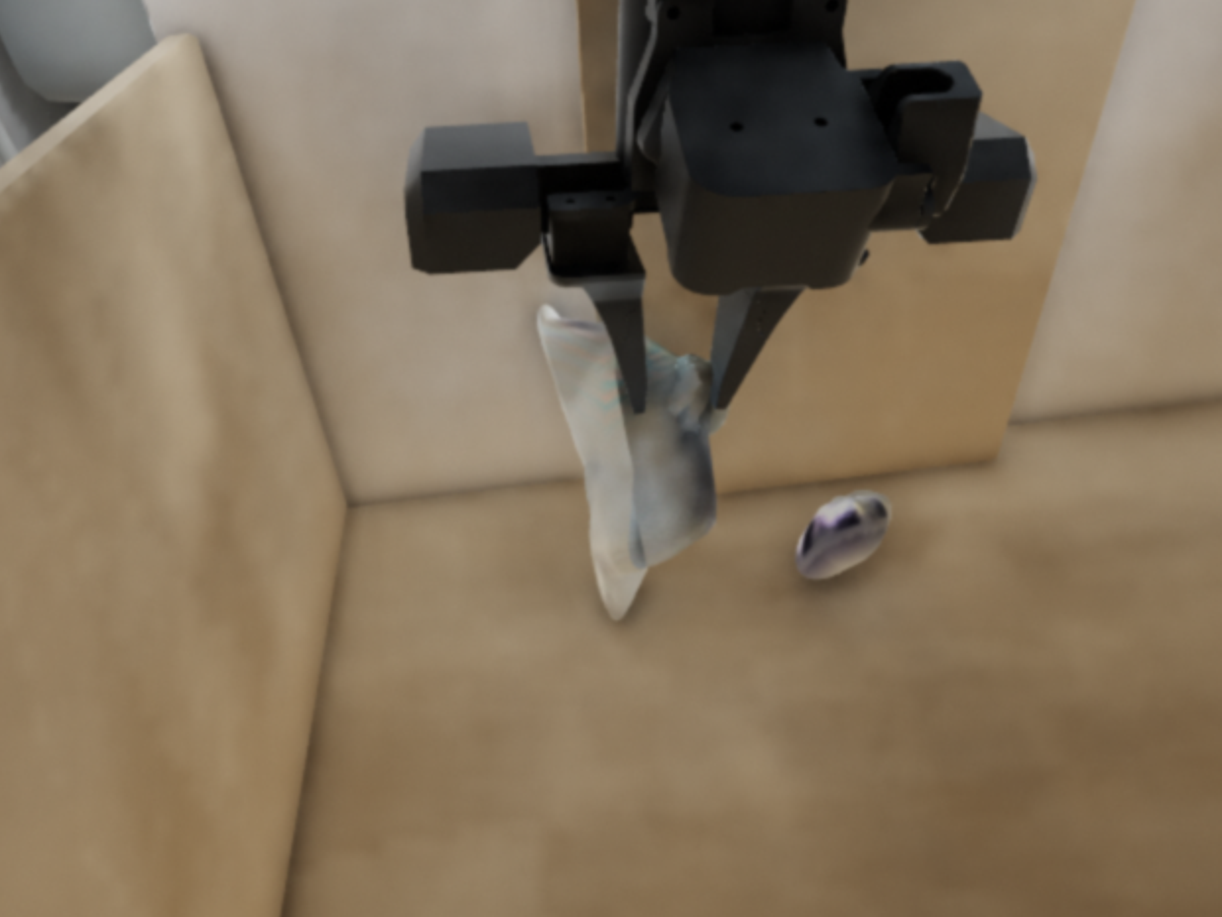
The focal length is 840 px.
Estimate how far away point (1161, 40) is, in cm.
32.9
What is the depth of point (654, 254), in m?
0.340
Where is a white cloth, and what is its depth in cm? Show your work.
Pixel: (648, 504)
Edges: (582, 461), (718, 430)
Apparent span = √((718 − 582)² + (461 − 430)²) = 139 px
Real span ≈ 5.5 cm
Depth = focal length × real span / apparent span = 840 × 5.5 / 139 = 33.2 cm
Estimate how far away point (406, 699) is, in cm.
34.6
